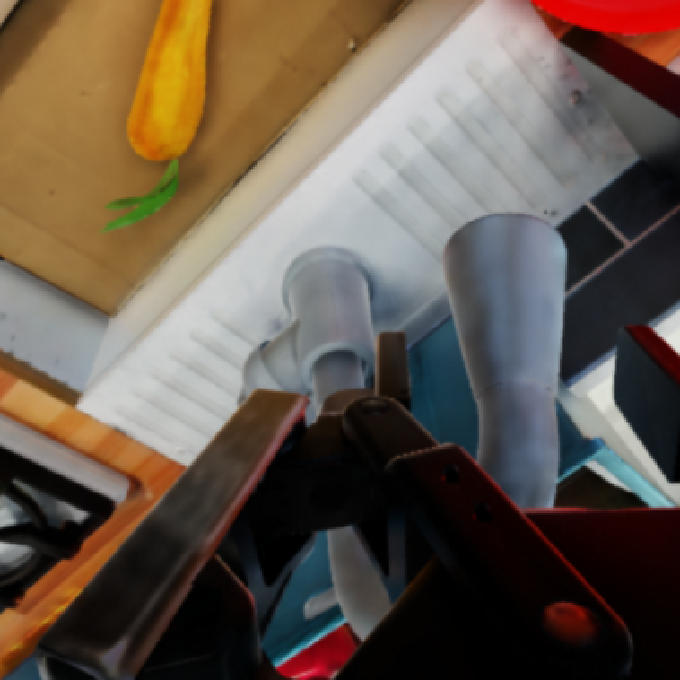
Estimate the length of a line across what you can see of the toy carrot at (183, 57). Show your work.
Actual size: about 2.8 cm
Edge pixels: (149, 48), (204, 63)
Apparent size = sqrt((204 - 149)^2 + (63 - 48)^2) = 57 px
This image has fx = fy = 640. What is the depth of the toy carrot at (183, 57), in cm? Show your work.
Distance = focal length * actual size / apparent size = 640 * 2.8 / 57 = 31.4 cm
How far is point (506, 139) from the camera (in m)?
0.31
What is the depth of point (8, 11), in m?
0.33
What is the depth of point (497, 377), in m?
0.16
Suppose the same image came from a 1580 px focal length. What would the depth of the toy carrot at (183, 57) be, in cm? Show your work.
Distance = focal length * actual size / apparent size = 1580 * 2.8 / 57 = 77.6 cm
